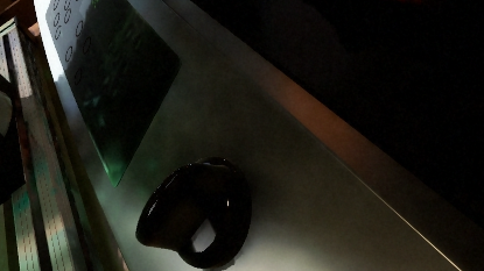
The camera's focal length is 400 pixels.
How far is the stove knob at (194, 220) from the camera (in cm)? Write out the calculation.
True size ≈ 4.5 cm
Edge pixels: (179, 256), (223, 158)
Size in pixels = √((223 − 179)² + (256 − 158)²) = 107 px
Distance = focal length × true size ÷ size in pixels = 400 × 4.5 ÷ 107 = 16.8 cm
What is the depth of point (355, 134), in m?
0.13
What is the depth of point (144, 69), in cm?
24.5
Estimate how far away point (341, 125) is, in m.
0.14
